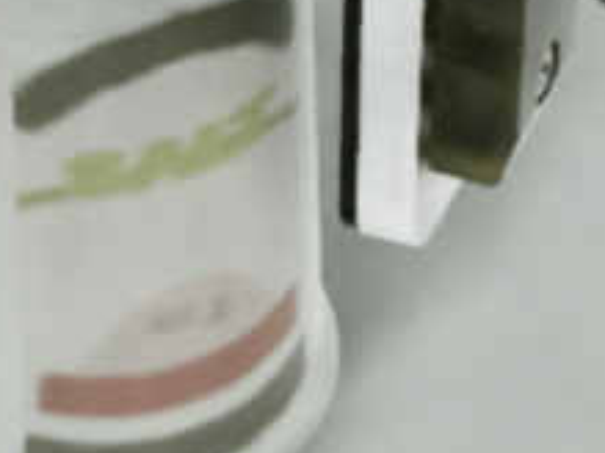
[request] What depth would a depth sensor at the camera report for the surface at <595, 280>? A rough figure will do.
[reply] 21 in
[request] What's the distance to the surface at <64, 75> from the camera position? A rough figure will do.
[reply] 19 in
[request] How far back from the lens is the surface at <236, 354>? A rough figure will do.
[reply] 20 in
[request] what is distance between the surface at <595, 280> and the surface at <64, 75>
A rough figure will do.
[reply] 3 in
[request] How far does the surface at <305, 423> lie from the point of view of this shot? A rough figure will do.
[reply] 21 in
